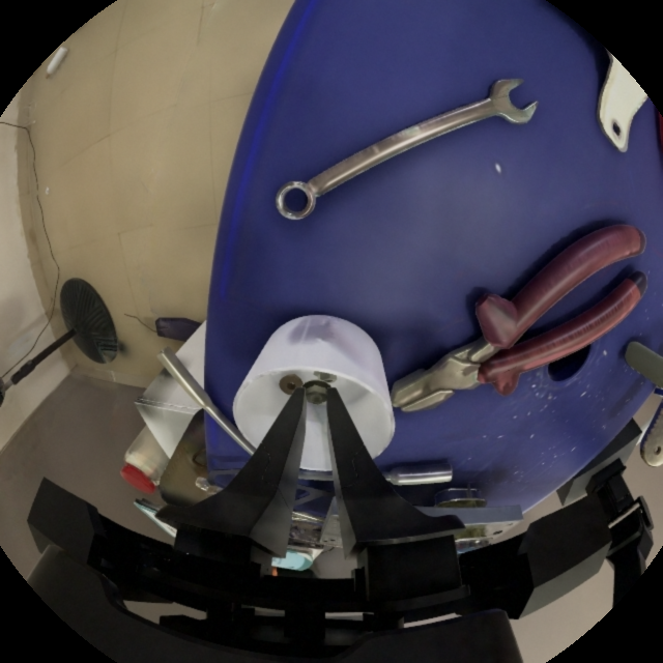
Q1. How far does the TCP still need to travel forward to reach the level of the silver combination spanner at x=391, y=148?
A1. 3.1 cm.

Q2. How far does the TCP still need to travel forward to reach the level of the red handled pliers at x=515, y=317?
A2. 1.1 cm.

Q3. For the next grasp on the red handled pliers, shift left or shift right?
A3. Right.

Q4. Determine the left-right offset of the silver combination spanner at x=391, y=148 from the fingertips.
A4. Right: 3.0 cm.

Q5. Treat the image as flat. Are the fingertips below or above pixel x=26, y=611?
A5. Above.

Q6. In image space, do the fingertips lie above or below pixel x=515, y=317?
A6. Below.

